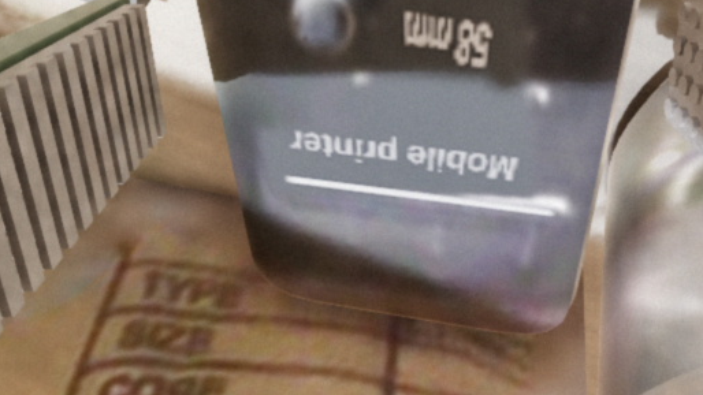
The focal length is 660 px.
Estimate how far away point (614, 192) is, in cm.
14.7
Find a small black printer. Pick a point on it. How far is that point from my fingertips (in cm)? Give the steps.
Where the fingertips would meet: at (409, 43), depth: about 11.9 cm
Small black printer: at (413, 56), depth: about 11.4 cm
Forward = object depth - fingertip depth = 11.4 - 11.9 = -0.5 cm
Right of the fingertips: about 0.1 cm
Down from the fingertips: about 0.3 cm
Total distance = sqrt(forward^2 + right^2 + down^2) = sqrt((-0.5)^2 + 0.1^2 + 0.3^2) = 0.6 cm
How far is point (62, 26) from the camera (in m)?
0.09
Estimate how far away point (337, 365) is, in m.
0.18
